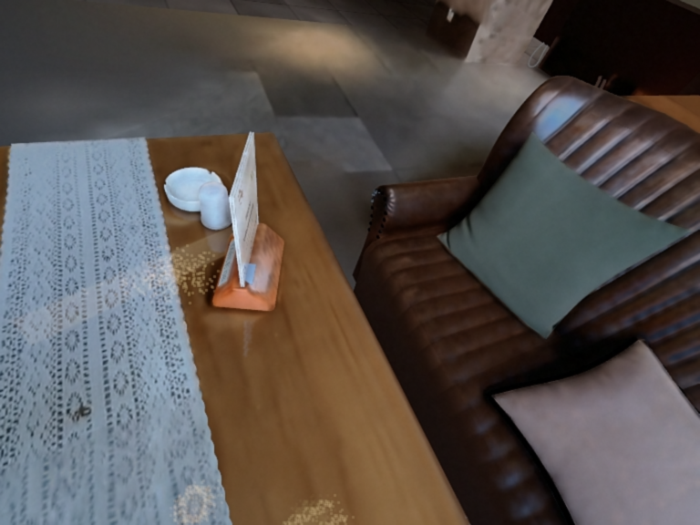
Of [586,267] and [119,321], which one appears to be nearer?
[119,321]

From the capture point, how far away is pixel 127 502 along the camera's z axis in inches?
12.63

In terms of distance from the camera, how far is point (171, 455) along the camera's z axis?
0.35 metres

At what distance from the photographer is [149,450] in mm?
349

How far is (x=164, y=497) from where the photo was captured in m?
0.33

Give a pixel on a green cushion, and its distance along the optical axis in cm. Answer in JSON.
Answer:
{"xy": [539, 224], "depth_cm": 88.7}

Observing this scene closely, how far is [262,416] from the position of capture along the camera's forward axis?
1.284ft

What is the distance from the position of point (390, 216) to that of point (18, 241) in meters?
0.82

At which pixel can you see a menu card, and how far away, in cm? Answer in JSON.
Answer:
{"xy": [247, 283], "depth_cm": 44.3}

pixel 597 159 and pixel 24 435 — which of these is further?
pixel 597 159

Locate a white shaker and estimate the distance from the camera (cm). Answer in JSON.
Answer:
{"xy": [214, 219], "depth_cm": 52.7}

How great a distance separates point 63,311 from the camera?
16.37 inches

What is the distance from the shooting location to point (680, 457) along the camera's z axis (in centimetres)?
66.0

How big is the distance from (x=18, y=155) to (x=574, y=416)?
3.800 ft

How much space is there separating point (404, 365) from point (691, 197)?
84.5 centimetres

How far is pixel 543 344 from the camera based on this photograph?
3.063 ft

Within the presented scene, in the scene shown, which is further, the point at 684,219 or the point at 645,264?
the point at 645,264

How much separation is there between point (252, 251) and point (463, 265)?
76.7 centimetres

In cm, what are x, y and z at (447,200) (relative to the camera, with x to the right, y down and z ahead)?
(32.4, -20.4, 110.1)

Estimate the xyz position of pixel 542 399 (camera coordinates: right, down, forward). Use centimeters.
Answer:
(43.3, 30.8, 74.6)
